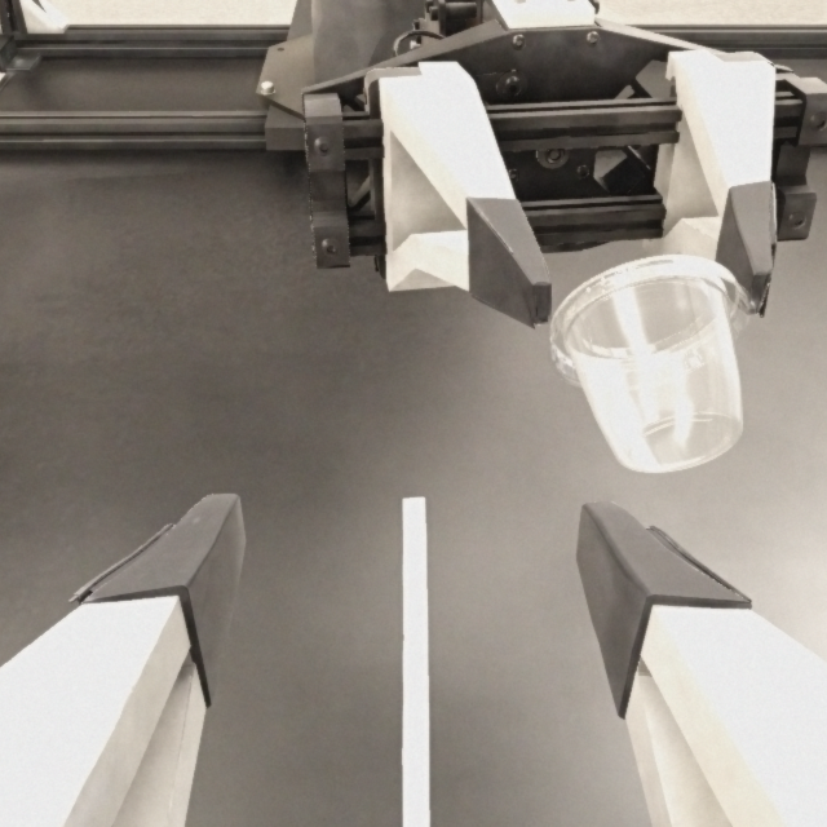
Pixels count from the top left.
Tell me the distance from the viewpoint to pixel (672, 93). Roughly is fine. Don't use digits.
Twenty-nine centimetres
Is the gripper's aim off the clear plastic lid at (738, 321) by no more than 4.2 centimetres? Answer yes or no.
No
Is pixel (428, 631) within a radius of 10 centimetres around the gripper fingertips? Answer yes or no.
No
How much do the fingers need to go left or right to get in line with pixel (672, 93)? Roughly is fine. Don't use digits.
Eight centimetres right
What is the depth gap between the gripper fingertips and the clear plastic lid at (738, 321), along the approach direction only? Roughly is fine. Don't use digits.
Nine centimetres
